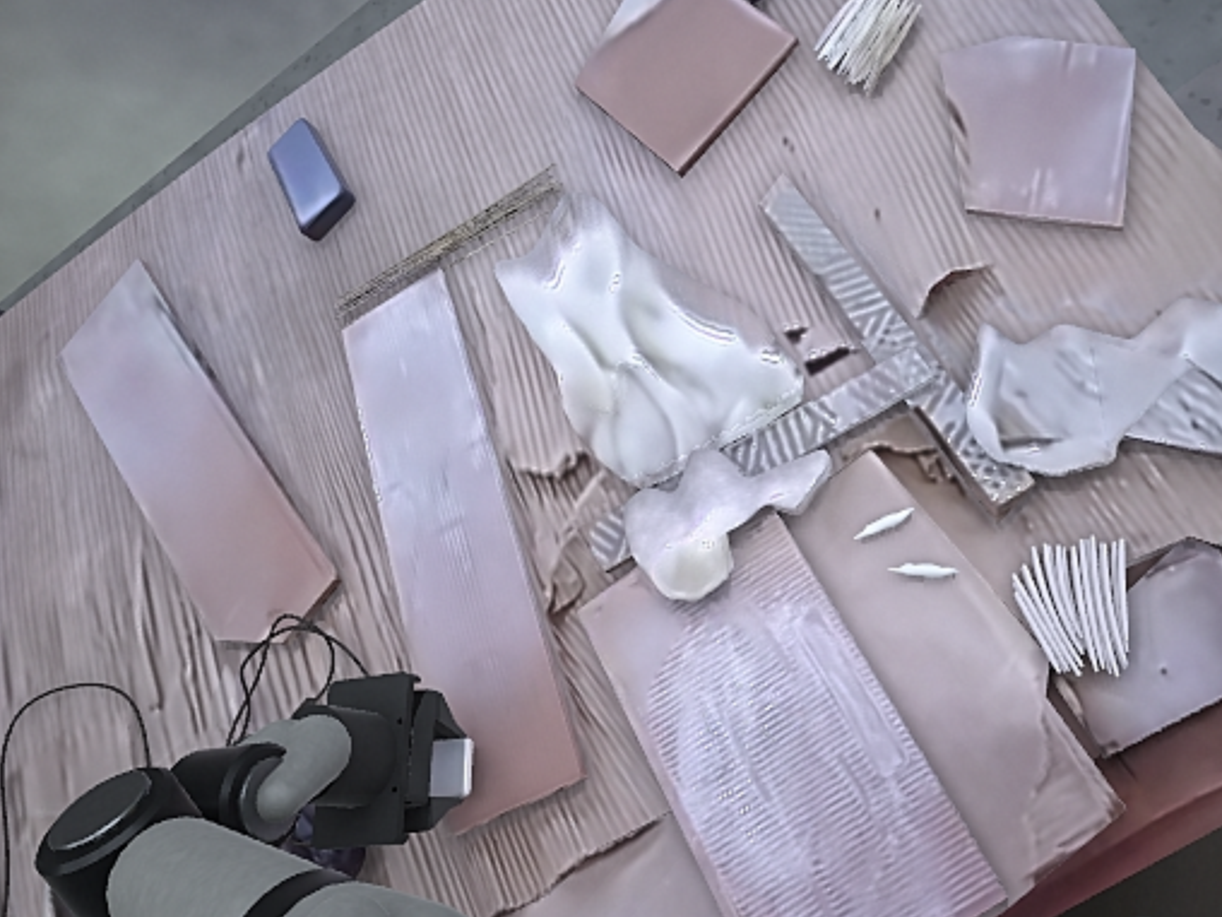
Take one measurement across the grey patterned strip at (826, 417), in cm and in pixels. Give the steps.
Physical size ≈ 15.5 cm
Edge pixels: (736, 467), (925, 364)
Size in pixels = √((925 - 736)² + (467 - 364)²) = 215 px
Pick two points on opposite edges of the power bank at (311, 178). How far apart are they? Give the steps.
Physical size ≈ 5.9 cm
Edge pixels: (284, 194), (336, 164)
Size in pixels = √((336 - 284)² + (194 - 164)²) = 60 px
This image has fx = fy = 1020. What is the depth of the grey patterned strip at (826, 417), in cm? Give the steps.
Distance = focal length × physical size / size in pixels = 1020 × 15.5 / 215 = 73.5 cm
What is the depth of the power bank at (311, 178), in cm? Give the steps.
Distance = focal length × physical size / size in pixels = 1020 × 5.9 / 60 = 100.3 cm
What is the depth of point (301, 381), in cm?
93.8
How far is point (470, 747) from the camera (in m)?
0.728
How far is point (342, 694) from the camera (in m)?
0.668
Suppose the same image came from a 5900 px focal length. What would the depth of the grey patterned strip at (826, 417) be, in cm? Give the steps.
Distance = focal length × physical size / size in pixels = 5900 × 15.5 / 215 = 425.3 cm
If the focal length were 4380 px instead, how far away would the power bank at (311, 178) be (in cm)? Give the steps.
Distance = focal length × physical size / size in pixels = 4380 × 5.9 / 60 = 430.7 cm
